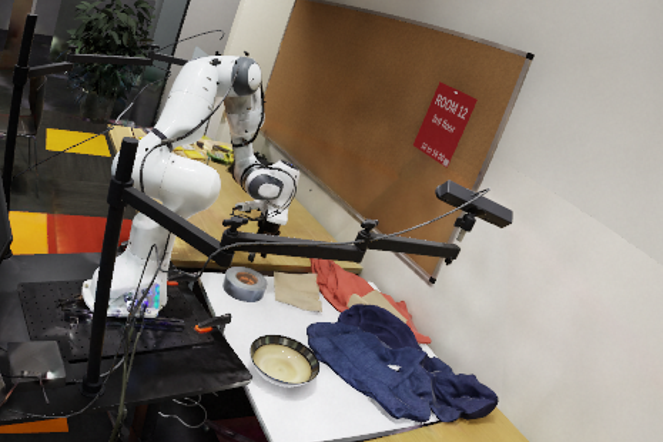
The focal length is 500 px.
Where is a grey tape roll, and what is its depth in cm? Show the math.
Pixel: (253, 290)
Edge pixels: (223, 277), (264, 291)
Apparent size = sqrt((264 - 223)^2 + (291 - 277)^2) = 43 px
Physical size: about 14.4 cm
Depth = focal length * physical size / apparent size = 500 * 14.4 / 43 = 167.4 cm
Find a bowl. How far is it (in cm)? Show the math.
Pixel: (283, 351)
Edge pixels: (252, 360), (319, 360)
Apparent size = 319 - 252 = 67 px
Physical size: about 18.9 cm
Depth = focal length * physical size / apparent size = 500 * 18.9 / 67 = 141.0 cm
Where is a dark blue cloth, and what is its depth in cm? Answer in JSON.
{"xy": [379, 351], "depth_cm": 146.5}
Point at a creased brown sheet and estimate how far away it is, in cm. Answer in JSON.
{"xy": [285, 293], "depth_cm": 175.4}
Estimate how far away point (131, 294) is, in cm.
111.7
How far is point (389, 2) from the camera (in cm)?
208.8
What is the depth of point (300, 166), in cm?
263.2
